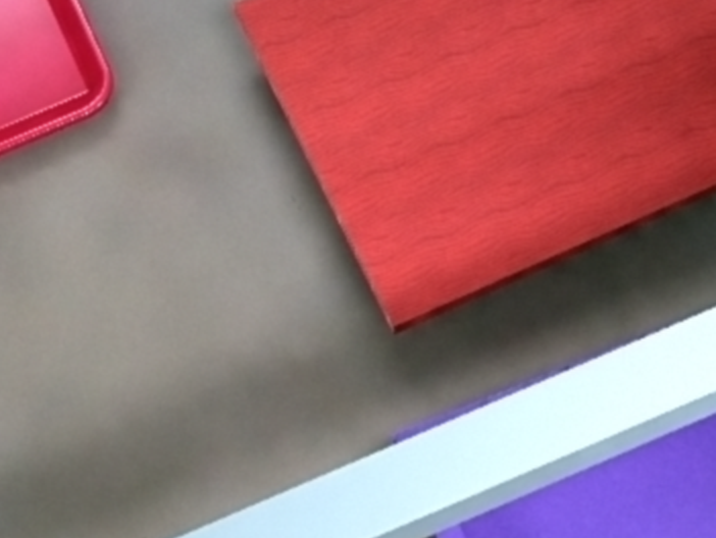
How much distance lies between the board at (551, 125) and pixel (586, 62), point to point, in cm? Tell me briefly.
7 cm or so.

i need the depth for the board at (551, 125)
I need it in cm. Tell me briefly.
Looks like 237 cm.

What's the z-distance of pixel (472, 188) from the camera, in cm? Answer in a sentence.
I'd estimate 235 cm.

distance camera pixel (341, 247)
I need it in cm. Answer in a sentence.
It's about 241 cm away.

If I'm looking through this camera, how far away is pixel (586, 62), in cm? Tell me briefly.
Somewhere near 239 cm.

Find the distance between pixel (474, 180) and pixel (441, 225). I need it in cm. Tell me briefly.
Around 5 cm, point to point.

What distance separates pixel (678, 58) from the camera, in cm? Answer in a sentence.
I'd say 238 cm.

